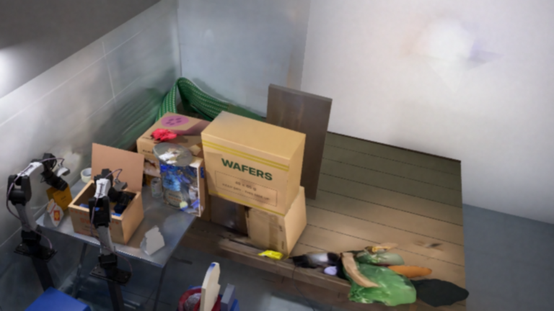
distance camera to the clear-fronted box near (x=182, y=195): 9 feet
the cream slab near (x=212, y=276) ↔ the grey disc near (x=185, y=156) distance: 2 feet
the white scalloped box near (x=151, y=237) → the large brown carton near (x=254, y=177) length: 2 feet
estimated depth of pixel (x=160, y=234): 8 feet
